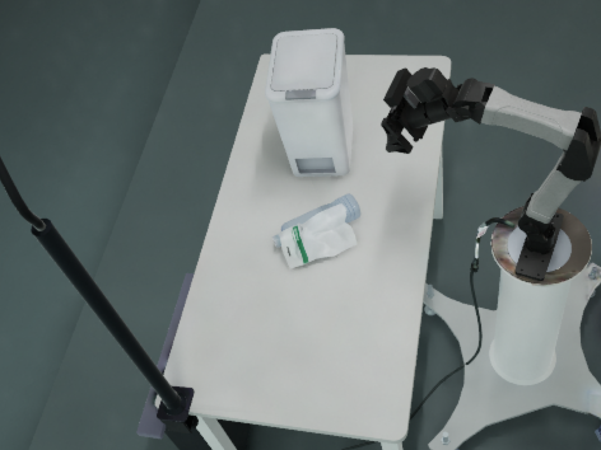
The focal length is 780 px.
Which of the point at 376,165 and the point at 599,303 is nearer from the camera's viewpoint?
the point at 376,165

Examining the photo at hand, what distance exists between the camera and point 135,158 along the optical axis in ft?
11.060

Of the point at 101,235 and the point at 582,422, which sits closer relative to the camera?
the point at 582,422

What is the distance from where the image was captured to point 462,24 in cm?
351.0

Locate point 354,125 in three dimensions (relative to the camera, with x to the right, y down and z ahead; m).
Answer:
(0.157, -0.290, 2.271)

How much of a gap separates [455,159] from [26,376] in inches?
71.89

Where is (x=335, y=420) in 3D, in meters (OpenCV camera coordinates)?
(0.079, 0.443, 1.775)

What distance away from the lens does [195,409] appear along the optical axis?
6.044 feet

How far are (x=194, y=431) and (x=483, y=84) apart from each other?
1.297 metres

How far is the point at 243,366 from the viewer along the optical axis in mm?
1887

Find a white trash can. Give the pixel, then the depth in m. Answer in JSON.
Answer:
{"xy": [303, 109], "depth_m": 1.933}

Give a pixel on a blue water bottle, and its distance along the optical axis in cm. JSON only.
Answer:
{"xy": [352, 211], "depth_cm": 203.7}

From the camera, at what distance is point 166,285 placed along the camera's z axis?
2.966m

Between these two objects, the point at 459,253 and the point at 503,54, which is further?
the point at 503,54

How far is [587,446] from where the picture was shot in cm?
239.2

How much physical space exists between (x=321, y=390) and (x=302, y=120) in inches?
26.34

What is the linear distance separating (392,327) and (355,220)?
1.087 ft

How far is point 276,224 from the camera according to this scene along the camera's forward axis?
2113 mm

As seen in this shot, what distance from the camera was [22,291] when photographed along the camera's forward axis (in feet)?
10.036
